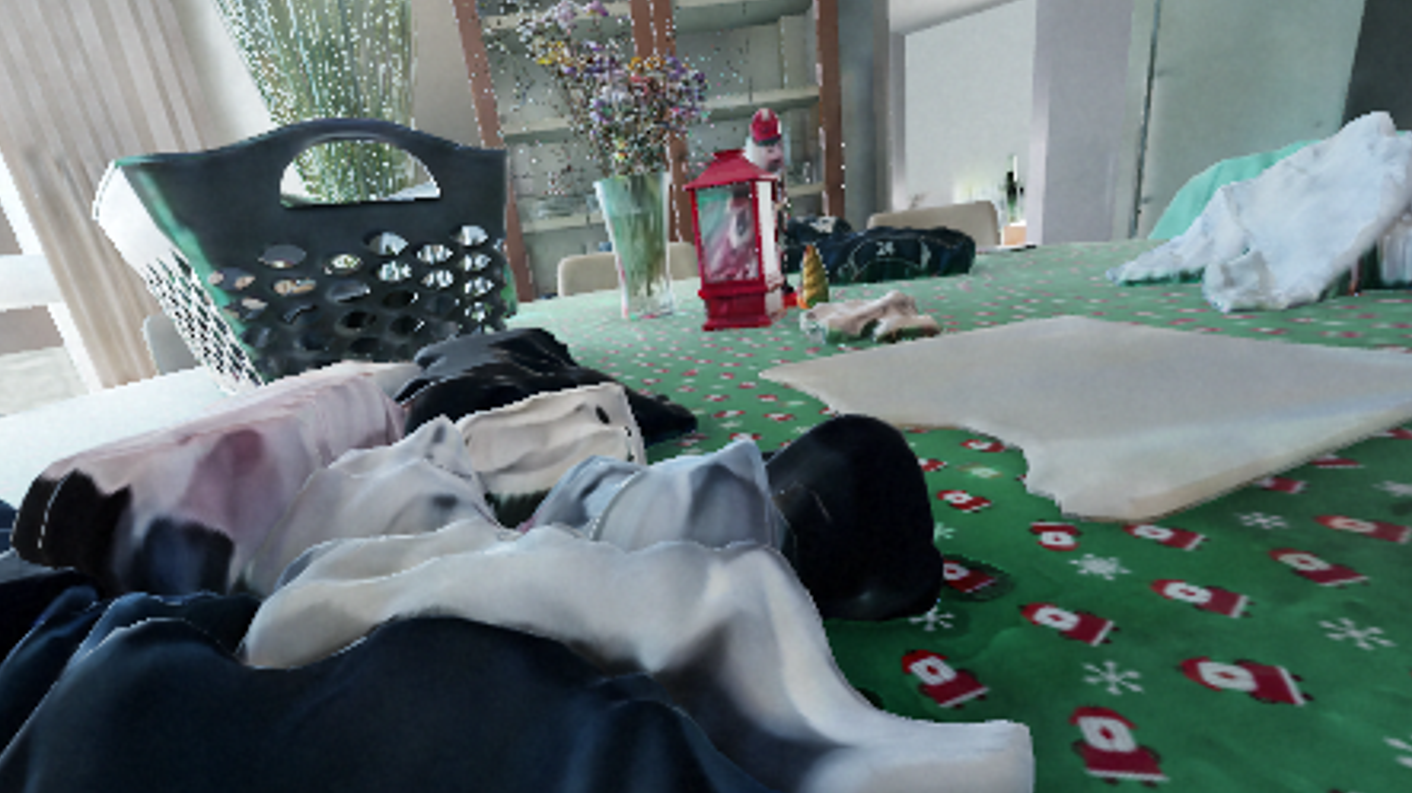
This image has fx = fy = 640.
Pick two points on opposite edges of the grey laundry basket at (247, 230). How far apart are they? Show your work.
Physical size ≈ 37.3 cm
Opposite edges: (143, 279), (506, 213)
Size in pixels = √((506 − 143)² + (279 − 213)²) = 369 px
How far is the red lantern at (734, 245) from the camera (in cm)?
69.4
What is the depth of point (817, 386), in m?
0.423
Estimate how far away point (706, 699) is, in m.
0.123
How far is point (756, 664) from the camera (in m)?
0.129
